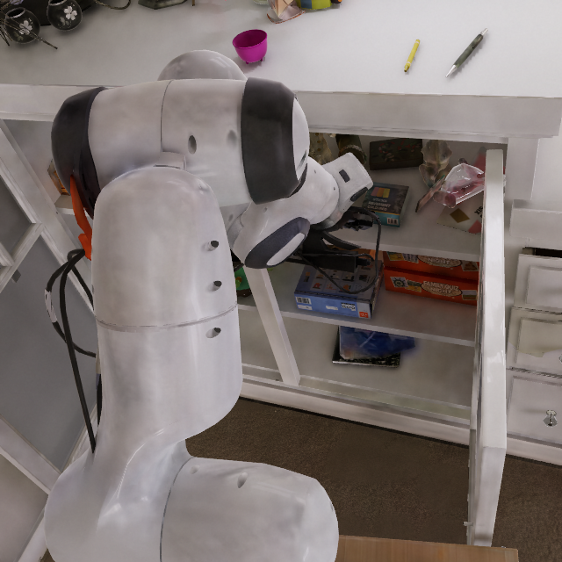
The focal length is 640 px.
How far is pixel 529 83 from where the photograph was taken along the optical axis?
89.7cm

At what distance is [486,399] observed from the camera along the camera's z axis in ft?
2.34

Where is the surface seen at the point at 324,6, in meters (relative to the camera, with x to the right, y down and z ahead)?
(0.078, -0.494, 1.151)

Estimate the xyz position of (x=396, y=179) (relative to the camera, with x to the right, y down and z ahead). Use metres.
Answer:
(0.253, -0.222, 1.403)

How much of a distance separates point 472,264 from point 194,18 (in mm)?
774

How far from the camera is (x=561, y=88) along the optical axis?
34.54 inches

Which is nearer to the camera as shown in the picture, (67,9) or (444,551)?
(444,551)

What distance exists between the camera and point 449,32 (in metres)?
1.03

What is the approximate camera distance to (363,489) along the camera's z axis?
5.473 feet

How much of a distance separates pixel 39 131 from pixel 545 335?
1.21m

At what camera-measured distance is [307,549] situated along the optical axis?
1.583 ft

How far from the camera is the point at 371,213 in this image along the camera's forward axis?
99.3 centimetres

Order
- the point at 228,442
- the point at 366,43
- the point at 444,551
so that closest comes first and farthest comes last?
the point at 444,551
the point at 366,43
the point at 228,442

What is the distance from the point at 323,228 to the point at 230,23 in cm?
46.7

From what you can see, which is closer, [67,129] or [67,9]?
[67,129]

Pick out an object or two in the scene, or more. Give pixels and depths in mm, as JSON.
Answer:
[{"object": "cabinet door", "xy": [485, 473], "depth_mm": 727}, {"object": "dark pen", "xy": [463, 60], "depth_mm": 952}]

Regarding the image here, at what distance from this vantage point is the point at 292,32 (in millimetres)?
1124

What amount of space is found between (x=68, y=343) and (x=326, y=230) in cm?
60.8
